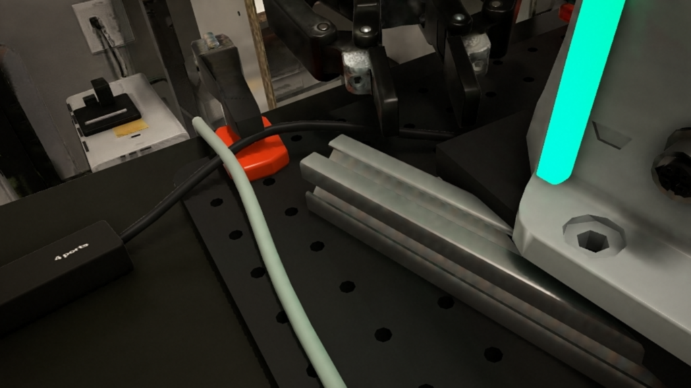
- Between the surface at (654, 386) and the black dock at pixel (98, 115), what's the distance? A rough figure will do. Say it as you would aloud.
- One hundred forty-five centimetres
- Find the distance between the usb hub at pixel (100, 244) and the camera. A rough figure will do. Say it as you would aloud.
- Twenty-four centimetres
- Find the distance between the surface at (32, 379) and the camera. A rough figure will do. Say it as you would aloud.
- Twenty-one centimetres
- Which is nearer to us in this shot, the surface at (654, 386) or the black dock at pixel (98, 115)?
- The surface at (654, 386)
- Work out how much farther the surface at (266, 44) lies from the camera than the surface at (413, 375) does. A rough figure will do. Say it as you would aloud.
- One hundred sixty-one centimetres
